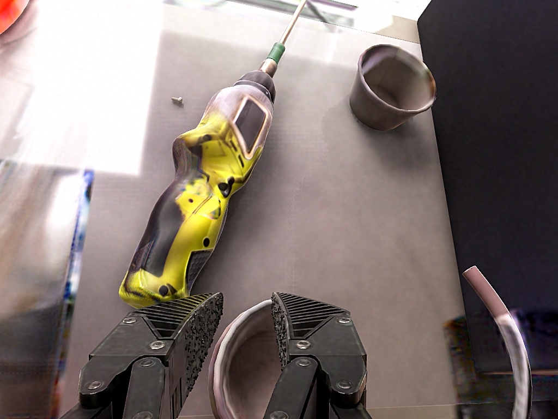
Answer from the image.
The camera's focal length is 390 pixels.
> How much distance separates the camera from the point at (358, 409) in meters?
Roughly 0.099 m.
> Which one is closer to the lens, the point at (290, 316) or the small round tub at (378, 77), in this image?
The point at (290, 316).
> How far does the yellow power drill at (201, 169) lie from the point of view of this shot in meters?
Roughly 0.272 m.
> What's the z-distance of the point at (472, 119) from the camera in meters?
Roughly 0.362 m.
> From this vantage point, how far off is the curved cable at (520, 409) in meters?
Roughly 0.255 m.
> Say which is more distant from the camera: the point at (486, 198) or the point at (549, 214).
The point at (486, 198).
